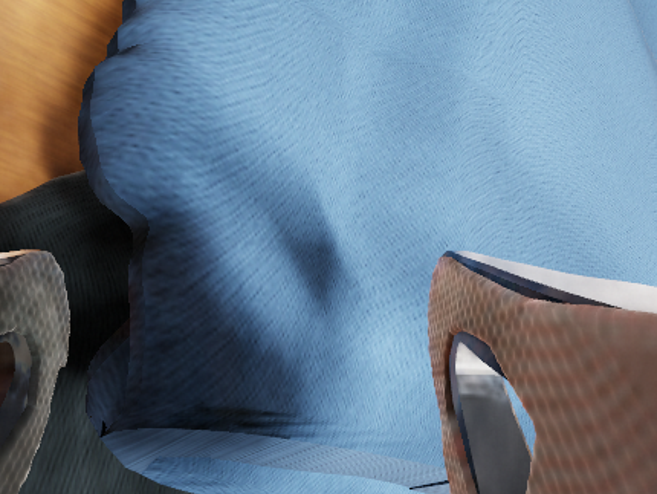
| distance from camera to the point at (187,355) | 10.3 cm |
| farther target (the point at (436,165), the point at (223,271)) | The point at (436,165) |
| distance from camera to the point at (32,300) | 8.6 cm |
| the point at (518,156) camera distance | 14.8 cm |
| depth to the point at (511,412) | 7.8 cm |
| the point at (223,271) ↔ the point at (32,300) distance | 2.9 cm |
| the point at (404,346) distance from viewpoint | 11.5 cm |
